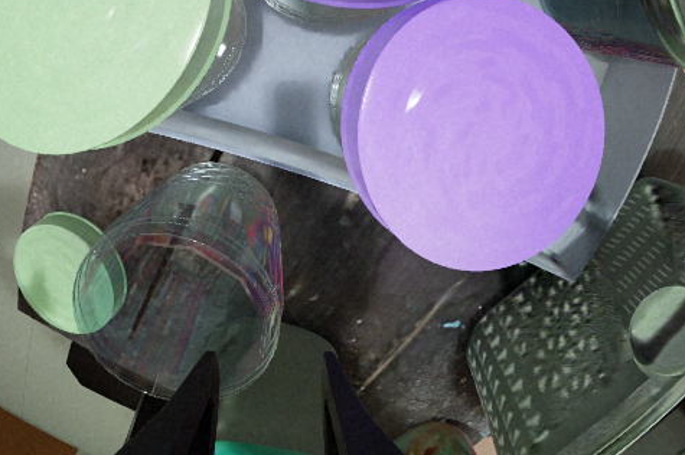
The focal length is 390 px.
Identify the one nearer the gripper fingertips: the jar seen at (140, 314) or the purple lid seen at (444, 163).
The purple lid.
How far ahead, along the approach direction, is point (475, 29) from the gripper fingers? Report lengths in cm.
3.0 centimetres.
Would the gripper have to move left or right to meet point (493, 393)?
Right.
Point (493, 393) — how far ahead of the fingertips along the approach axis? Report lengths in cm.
4.5 centimetres.
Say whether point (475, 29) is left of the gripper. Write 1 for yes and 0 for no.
0
